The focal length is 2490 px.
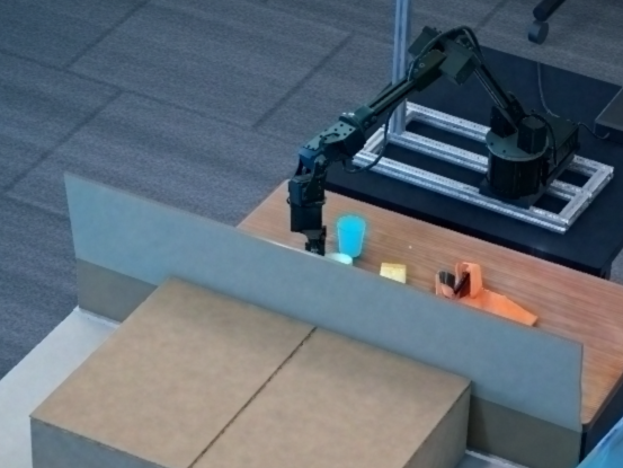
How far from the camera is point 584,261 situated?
3868mm

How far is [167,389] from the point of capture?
350.0cm

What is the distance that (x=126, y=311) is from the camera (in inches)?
150.30

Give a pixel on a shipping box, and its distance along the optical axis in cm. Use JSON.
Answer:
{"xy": [187, 440], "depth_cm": 341.0}

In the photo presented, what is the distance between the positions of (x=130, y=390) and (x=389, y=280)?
395mm

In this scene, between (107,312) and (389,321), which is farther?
(107,312)

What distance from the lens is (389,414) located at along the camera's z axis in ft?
11.377

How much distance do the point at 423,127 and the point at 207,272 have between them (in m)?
0.645

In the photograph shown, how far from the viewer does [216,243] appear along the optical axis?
3.622m

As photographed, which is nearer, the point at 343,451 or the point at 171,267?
the point at 343,451

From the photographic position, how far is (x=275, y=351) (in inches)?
140.89

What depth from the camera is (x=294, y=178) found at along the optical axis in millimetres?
3622

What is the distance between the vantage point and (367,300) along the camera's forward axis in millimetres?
3538

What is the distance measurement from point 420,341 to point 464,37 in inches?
18.78

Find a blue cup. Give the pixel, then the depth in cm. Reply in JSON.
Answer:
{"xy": [349, 229], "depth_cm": 382.3}

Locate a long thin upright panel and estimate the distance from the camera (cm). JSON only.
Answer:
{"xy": [530, 389], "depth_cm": 348.9}

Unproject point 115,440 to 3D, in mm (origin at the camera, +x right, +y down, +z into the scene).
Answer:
(-268, 282, 3406)

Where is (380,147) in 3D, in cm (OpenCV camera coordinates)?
(11.3, -14.3, 410.1)

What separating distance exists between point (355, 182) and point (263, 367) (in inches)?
22.56

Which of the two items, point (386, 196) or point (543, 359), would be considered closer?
point (543, 359)
